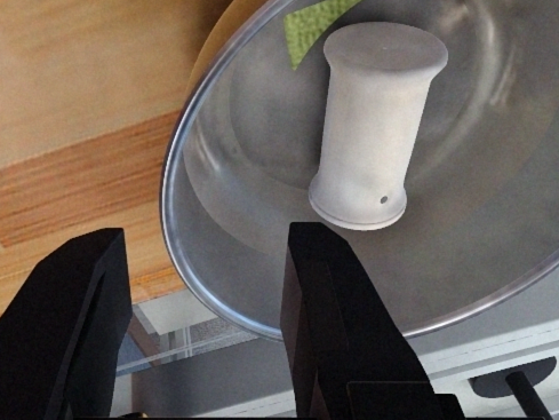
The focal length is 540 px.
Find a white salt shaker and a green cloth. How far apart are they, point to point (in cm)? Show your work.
White salt shaker: at (370, 131), depth ≈ 13.7 cm
Green cloth: at (304, 25), depth ≈ 14.5 cm
Offset across the image ≈ 3.4 cm
Depth offset = 14.5 − 13.7 = 0.8 cm
Distance = √(offset across the image² + depth offset²) = √(3.4² + 0.8²) = 3.5 cm
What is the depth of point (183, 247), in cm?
12.9
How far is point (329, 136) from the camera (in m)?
0.15
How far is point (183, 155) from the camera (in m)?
0.14
